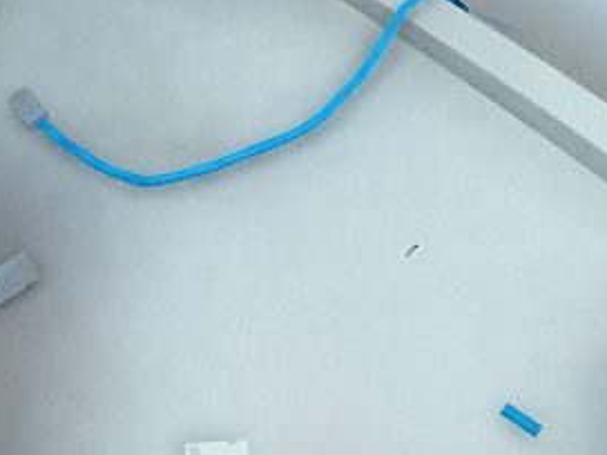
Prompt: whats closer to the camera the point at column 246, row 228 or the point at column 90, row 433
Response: point at column 90, row 433

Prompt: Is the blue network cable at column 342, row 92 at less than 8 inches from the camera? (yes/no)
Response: no

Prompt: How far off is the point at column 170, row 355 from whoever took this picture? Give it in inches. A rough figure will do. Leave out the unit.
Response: 11

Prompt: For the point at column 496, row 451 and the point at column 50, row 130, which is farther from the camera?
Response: point at column 50, row 130

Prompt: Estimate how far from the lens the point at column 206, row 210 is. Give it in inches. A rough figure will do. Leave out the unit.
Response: 13

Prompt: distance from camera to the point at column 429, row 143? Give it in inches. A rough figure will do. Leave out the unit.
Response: 13

